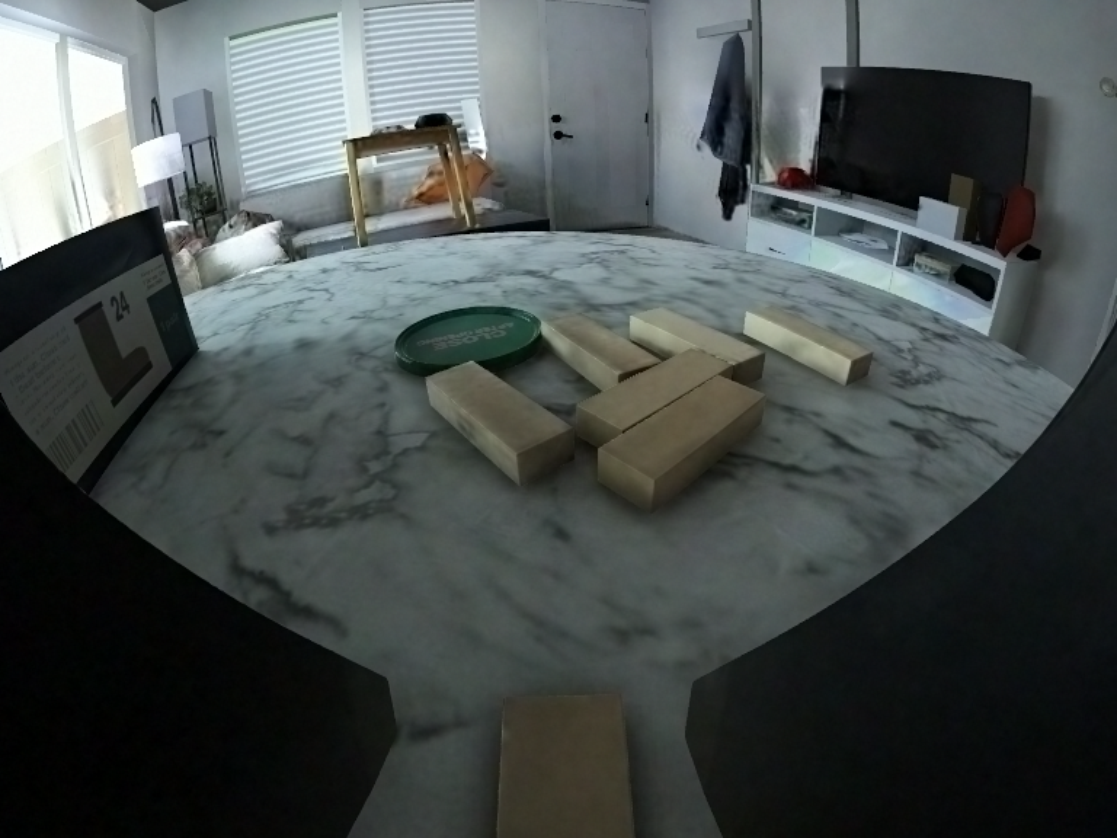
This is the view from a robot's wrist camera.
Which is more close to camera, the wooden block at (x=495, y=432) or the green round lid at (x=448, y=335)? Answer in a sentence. The wooden block at (x=495, y=432) and the green round lid at (x=448, y=335) differ in depth, and the closer of them is the wooden block.
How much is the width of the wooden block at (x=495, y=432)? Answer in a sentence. The real width of the wooden block at (x=495, y=432) is roughly 2.7 cm.
